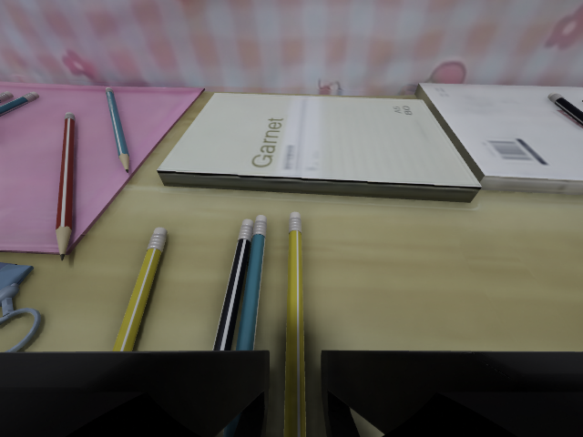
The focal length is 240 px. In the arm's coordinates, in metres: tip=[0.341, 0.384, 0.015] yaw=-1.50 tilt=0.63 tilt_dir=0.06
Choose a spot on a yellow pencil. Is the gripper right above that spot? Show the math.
Yellow pencil: pixel (296, 309)
Spot straight below the gripper: (294, 376)
Gap right in the image ≈ 0.001 m
Gap up in the image ≈ 0.024 m
Image right, in the arm's axes = (cos(yaw), sin(yaw)) = (cos(-1.50), sin(-1.50)) = (0.071, -0.997)
Image up, in the arm's axes = (-sin(yaw), cos(yaw)) = (0.997, 0.071)
Move = gap right × image right + gap up × image up = 0.001 × (0.071, -0.997) + 0.024 × (0.997, 0.071) = (0.024, 0.001) m
New position = tip + move = (0.341, 0.384) + (0.024, 0.001) = (0.365, 0.385) m
Length of the move = √(0.024² + 0.001²) = 0.024 m
Lined up (within 0.02 m)? 0.024 ≥ 0.02, so no
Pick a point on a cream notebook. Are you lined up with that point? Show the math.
Cream notebook: pixel (322, 164)
Spot straight below the gripper: (294, 376)
Gap right in the image ≈ 0.021 m
Gap up in the image ≈ 0.122 m
Image right, in the arm's axes = (cos(yaw), sin(yaw)) = (cos(-1.50), sin(-1.50)) = (0.071, -0.997)
Image up, in the arm's axes = (-sin(yaw), cos(yaw)) = (0.997, 0.071)
Move = gap right × image right + gap up × image up = 0.021 × (0.071, -0.997) + 0.122 × (0.997, 0.071) = (0.123, -0.012) m
New position = tip + move = (0.341, 0.384) + (0.123, -0.012) = (0.464, 0.372) m
Length of the move = √(0.123² + (-0.012)²) = 0.124 m
Lined up (within 0.02 m)? 0.124 ≥ 0.02, so no
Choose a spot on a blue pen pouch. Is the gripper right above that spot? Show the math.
Blue pen pouch: pixel (14, 272)
Spot straight below the gripper: (294, 376)
Gap right in the image ≈ -0.137 m
Gap up in the image ≈ 0.044 m
Image right, in the arm's axes = (cos(yaw), sin(yaw)) = (cos(-1.50), sin(-1.50)) = (0.071, -0.997)
Image up, in the arm's axes = (-sin(yaw), cos(yaw)) = (0.997, 0.071)
Move = gap right × image right + gap up × image up = -0.137 × (0.071, -0.997) + 0.044 × (0.997, 0.071) = (0.034, 0.140) m
New position = tip + move = (0.341, 0.384) + (0.034, 0.140) = (0.375, 0.524) m
Length of the move = √(0.034² + 0.140²) = 0.144 m
Lined up (within 0.02 m)? 0.144 ≥ 0.02, so no
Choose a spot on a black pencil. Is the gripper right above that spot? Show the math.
Black pencil: pixel (236, 282)
Spot straight below the gripper: (294, 376)
Gap right in the image ≈ -0.026 m
Gap up in the image ≈ 0.037 m
Image right, in the arm's axes = (cos(yaw), sin(yaw)) = (cos(-1.50), sin(-1.50)) = (0.071, -0.997)
Image up, in the arm's axes = (-sin(yaw), cos(yaw)) = (0.997, 0.071)
Move = gap right × image right + gap up × image up = -0.026 × (0.071, -0.997) + 0.037 × (0.997, 0.071) = (0.035, 0.029) m
New position = tip + move = (0.341, 0.384) + (0.035, 0.029) = (0.376, 0.413) m
Length of the move = √(0.035² + 0.029²) = 0.045 m
Lined up (within 0.02 m)? 0.045 ≥ 0.02, so no
